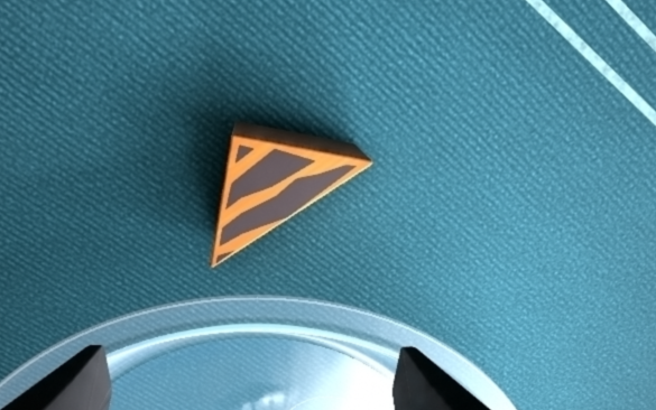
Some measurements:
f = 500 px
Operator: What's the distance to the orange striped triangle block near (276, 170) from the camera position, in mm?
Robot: 143 mm
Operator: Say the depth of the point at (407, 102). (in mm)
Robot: 170 mm
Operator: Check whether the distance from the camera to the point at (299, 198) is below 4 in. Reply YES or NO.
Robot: NO
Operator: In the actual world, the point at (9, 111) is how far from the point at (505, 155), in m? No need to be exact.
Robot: 0.17 m
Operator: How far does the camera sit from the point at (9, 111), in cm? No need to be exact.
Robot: 15 cm
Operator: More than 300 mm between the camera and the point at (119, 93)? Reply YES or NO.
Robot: NO
